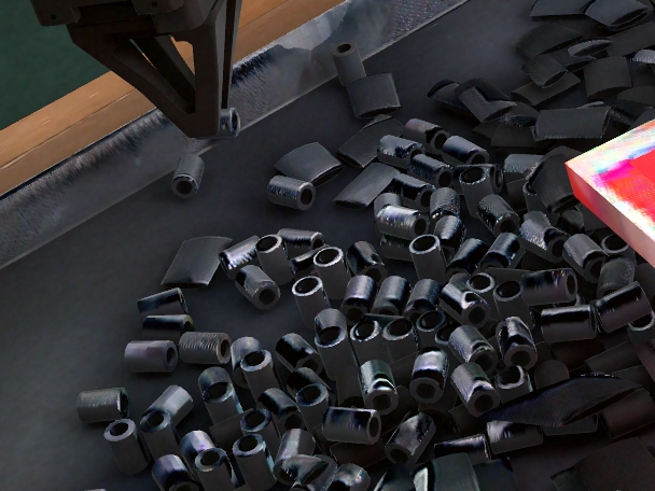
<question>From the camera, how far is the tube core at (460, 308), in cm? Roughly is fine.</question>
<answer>81cm</answer>
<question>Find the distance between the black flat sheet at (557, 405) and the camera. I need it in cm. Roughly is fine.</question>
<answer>76cm</answer>
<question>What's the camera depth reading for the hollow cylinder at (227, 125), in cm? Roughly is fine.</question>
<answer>93cm</answer>
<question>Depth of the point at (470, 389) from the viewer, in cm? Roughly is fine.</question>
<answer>77cm</answer>
